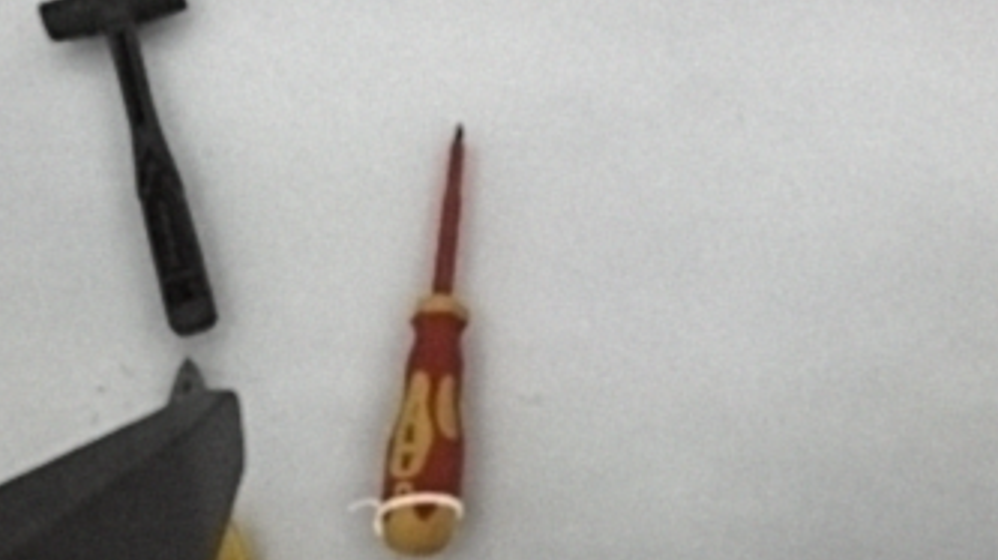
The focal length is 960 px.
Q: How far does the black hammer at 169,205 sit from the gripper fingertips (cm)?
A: 37.5 centimetres
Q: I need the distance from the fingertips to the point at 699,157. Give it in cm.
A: 36.9 centimetres
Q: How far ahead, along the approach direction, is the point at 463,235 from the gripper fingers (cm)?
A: 32.4 centimetres
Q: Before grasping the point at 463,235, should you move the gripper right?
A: no
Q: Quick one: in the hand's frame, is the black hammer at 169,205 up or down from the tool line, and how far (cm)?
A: down: 7.4 centimetres
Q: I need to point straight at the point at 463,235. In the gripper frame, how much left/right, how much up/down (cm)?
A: left: 5.0 centimetres / down: 8.9 centimetres
